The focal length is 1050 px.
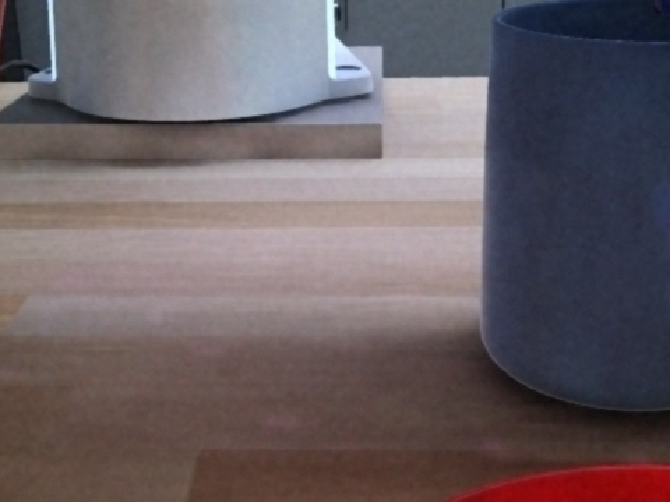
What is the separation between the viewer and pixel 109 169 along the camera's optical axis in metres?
0.505

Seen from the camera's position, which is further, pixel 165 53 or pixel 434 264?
pixel 165 53

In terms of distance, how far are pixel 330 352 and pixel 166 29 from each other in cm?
23.7

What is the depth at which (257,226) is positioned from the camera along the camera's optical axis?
1.400 ft

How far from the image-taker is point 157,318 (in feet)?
1.129

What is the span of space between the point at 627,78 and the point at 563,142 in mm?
22

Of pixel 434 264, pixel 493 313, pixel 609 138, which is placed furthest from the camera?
pixel 434 264

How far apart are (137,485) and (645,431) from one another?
0.131 m

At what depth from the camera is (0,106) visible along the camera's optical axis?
0.633m

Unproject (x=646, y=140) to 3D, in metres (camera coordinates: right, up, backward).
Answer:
(0.074, 0.026, -0.251)

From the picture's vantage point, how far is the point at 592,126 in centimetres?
25.4

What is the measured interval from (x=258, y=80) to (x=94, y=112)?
0.276 ft

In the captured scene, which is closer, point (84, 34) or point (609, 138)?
point (609, 138)

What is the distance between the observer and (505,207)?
281mm

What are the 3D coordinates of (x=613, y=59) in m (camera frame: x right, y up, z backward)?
(0.065, 0.045, -0.247)

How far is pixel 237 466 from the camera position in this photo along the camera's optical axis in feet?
0.858

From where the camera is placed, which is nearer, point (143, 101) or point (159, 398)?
point (159, 398)

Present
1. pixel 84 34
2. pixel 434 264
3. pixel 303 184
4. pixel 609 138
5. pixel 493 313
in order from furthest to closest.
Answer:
pixel 84 34 > pixel 303 184 > pixel 434 264 > pixel 493 313 > pixel 609 138

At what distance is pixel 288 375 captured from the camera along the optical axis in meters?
0.306

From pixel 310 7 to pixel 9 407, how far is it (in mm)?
300

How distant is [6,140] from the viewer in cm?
52.0

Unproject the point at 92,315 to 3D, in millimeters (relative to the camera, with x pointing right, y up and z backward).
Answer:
(-81, -22, -347)

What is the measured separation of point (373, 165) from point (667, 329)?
254mm
